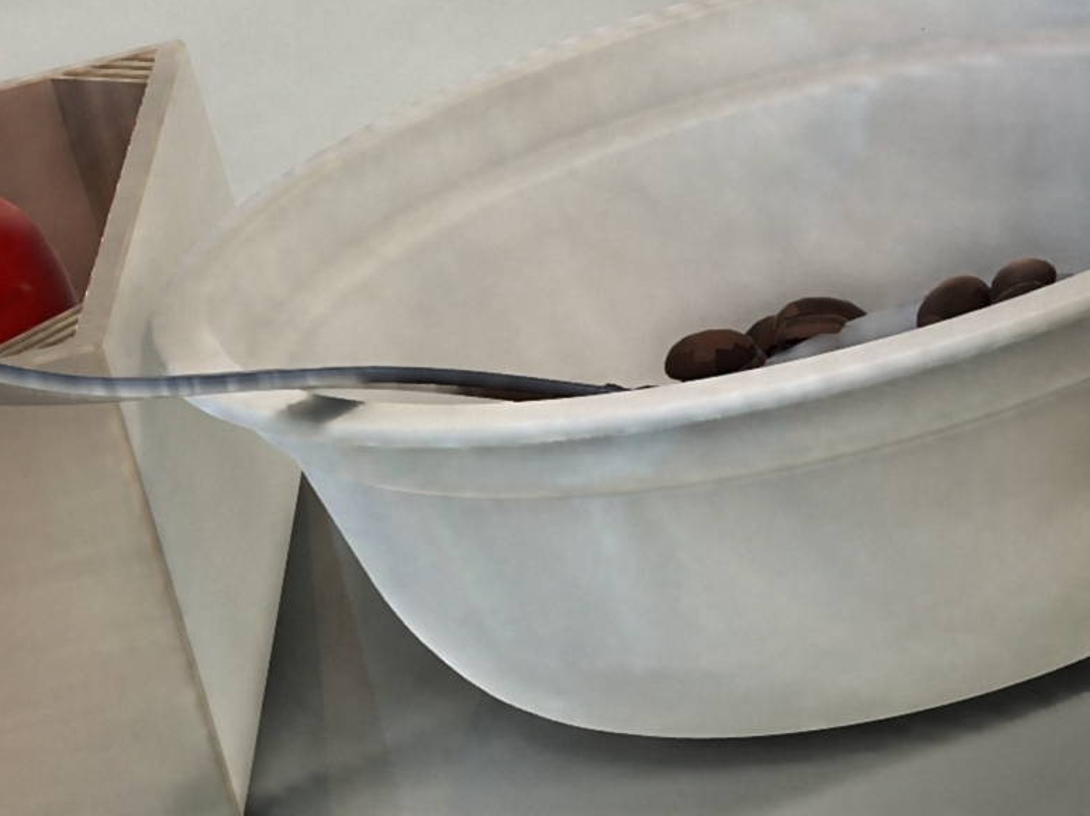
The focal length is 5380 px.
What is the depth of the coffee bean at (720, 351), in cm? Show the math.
Actual size ≈ 1.2 cm
Endpoints: (664, 361), (756, 345)
Size in pixels = √((756 − 664)² + (361 − 345)²) = 93 px
Distance = focal length × actual size / size in pixels = 5380 × 1.2 / 93 = 69.4 cm
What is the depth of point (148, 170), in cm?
66.3
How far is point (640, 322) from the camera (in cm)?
68.2
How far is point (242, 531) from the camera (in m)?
0.666
